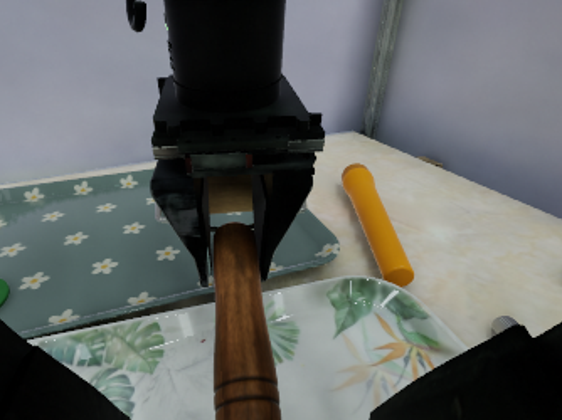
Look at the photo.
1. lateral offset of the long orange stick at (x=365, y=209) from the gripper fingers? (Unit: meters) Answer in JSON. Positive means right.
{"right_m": 0.151}
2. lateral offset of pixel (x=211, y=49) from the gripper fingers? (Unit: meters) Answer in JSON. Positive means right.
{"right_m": -0.018}
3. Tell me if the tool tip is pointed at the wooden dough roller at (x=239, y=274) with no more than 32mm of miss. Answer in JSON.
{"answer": true}
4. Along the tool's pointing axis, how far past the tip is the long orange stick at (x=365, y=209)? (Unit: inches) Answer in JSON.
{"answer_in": 13.1}
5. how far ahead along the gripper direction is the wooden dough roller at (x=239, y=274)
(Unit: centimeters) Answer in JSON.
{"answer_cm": 9.0}
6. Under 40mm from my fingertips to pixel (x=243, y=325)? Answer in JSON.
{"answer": false}
